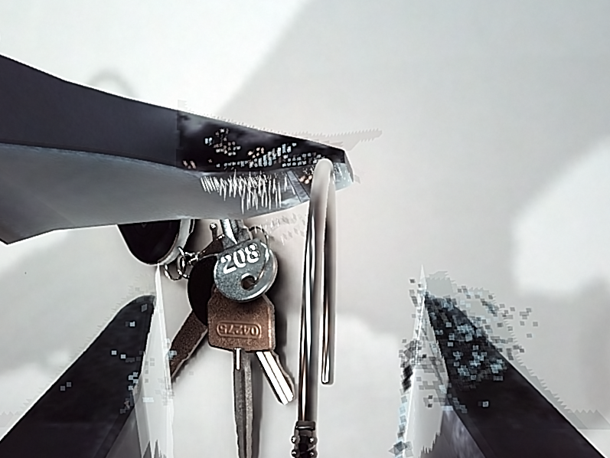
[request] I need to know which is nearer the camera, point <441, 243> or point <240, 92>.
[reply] Should be point <441, 243>.
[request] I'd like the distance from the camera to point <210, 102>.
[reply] Looks like 31.9 cm.
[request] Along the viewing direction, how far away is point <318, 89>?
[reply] Around 28.4 cm.
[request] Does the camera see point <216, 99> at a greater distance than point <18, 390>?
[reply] No
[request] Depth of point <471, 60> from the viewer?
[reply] It's roughly 24.6 cm from the lens.
